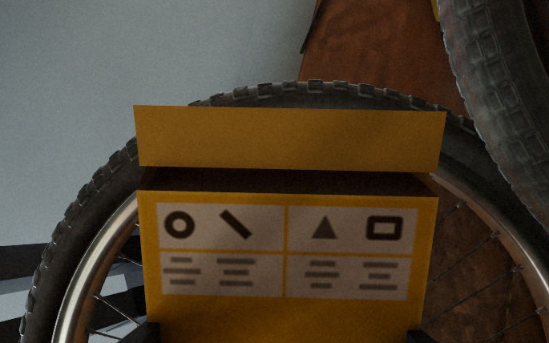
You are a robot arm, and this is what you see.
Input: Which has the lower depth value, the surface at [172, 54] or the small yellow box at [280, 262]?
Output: The small yellow box at [280, 262] is closer to the camera.
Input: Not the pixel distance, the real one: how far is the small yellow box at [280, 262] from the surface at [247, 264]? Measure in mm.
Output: Somewhere around 8 millimeters.
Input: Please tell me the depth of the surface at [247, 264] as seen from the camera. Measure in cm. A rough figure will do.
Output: The camera is 9 centimeters from the surface at [247, 264].
